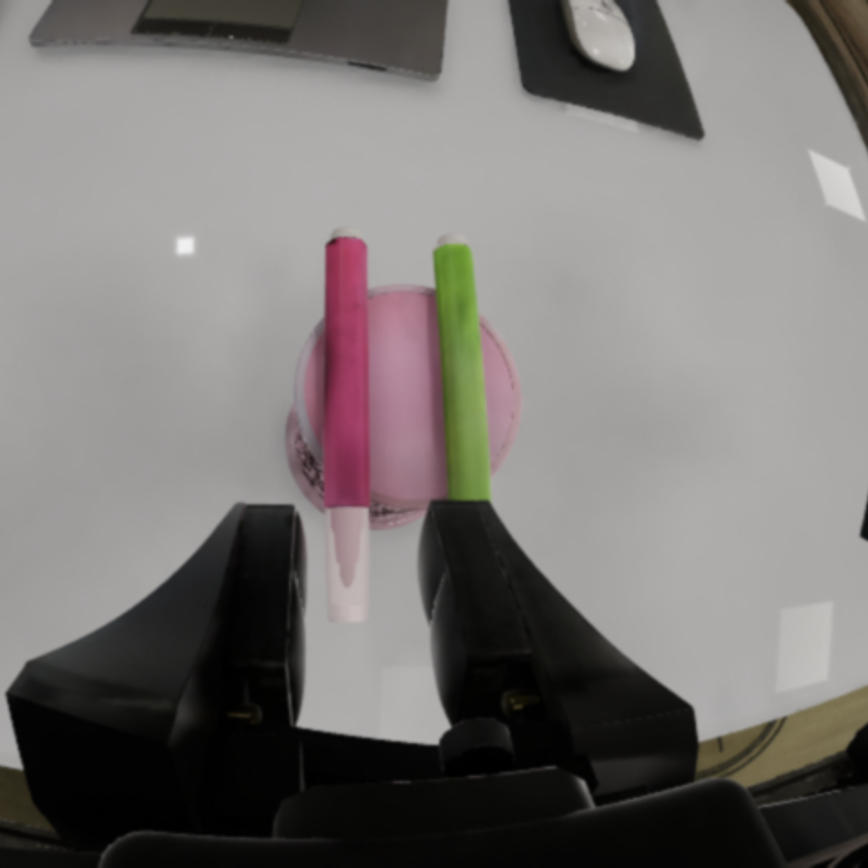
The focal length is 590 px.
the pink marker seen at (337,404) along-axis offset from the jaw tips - 2.7 in.
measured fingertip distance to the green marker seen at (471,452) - 2.8 in.
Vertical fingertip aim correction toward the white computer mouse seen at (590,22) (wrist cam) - Up.
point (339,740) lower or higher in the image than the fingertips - Lower.
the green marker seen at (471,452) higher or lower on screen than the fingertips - Higher.
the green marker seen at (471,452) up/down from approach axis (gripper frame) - 0.4 in down.
